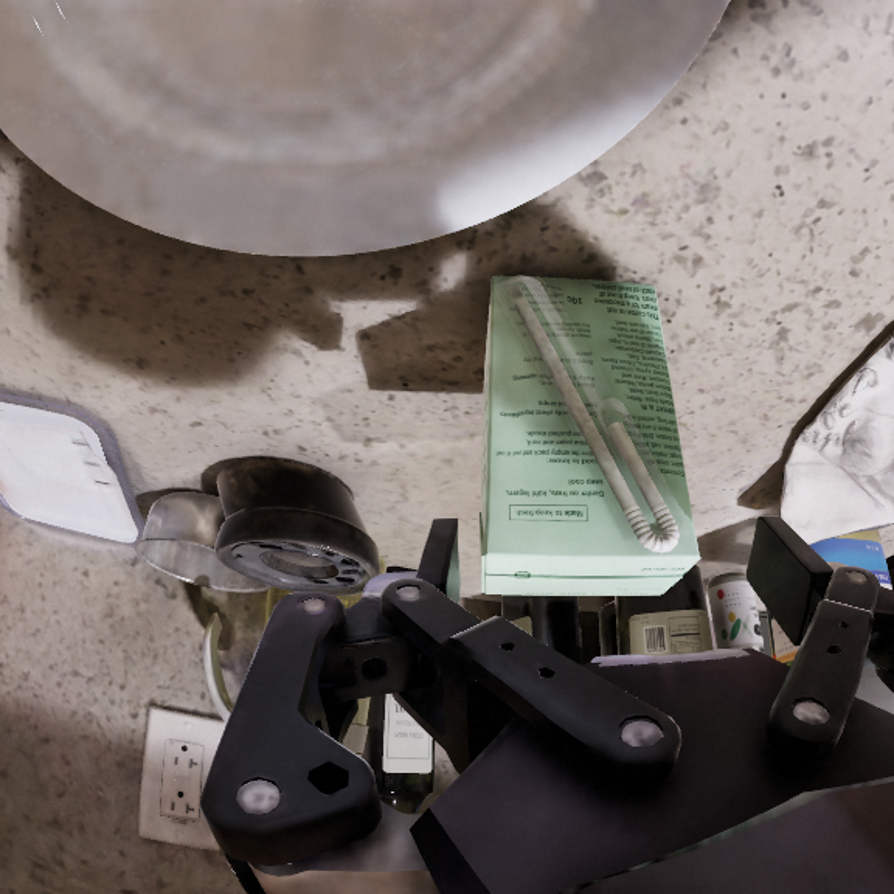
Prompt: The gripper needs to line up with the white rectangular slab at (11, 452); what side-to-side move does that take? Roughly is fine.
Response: It comes to 0.37m left.

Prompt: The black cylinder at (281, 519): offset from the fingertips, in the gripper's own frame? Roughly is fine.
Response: Go 0.15m left, 0.04m down and 0.11m forward.

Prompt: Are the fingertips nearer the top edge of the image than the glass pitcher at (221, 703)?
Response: Yes.

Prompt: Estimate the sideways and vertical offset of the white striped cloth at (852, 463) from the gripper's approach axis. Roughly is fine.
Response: Shift 0.17m right and 0.02m down.

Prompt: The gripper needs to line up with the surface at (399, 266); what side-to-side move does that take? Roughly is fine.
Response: It comes to 0.07m left.

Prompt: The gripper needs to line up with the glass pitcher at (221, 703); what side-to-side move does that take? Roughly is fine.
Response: It comes to 0.24m left.

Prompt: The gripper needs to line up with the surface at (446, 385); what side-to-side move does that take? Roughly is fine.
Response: It comes to 0.06m left.

